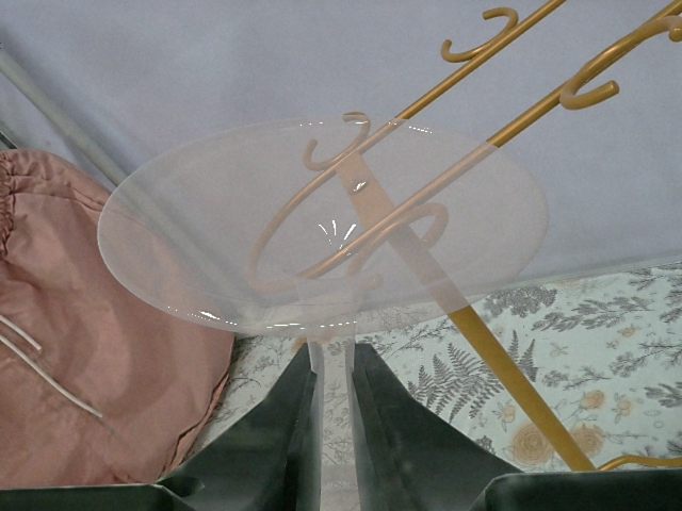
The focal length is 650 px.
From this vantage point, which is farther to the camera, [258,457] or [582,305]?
[582,305]

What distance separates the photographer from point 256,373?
871mm

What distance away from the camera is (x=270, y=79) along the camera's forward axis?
25.49 inches

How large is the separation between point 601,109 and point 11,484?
2.098 feet

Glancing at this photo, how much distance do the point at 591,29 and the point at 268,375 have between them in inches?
22.14

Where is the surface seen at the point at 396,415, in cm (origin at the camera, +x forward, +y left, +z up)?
(9.8, -0.8, -2.4)

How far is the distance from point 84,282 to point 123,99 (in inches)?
8.52

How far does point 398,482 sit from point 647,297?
1.804 ft

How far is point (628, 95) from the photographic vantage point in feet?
1.69

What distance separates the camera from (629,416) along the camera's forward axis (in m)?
0.49

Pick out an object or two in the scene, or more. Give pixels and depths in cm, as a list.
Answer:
- gold metal rack (482, 333): 26.5 cm
- pipe garment stand (75, 132): 77.8 cm
- translucent pink wine glass (394, 198): 11.0 cm

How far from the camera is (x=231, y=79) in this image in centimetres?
66.8

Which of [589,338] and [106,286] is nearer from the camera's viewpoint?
[589,338]

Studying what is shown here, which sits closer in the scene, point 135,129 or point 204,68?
point 204,68

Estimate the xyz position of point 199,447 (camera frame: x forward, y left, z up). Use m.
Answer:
(0.824, 0.179, -0.243)

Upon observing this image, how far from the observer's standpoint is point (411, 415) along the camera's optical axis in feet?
0.32

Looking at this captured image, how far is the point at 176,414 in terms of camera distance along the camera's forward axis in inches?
31.66

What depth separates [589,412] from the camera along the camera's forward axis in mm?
513
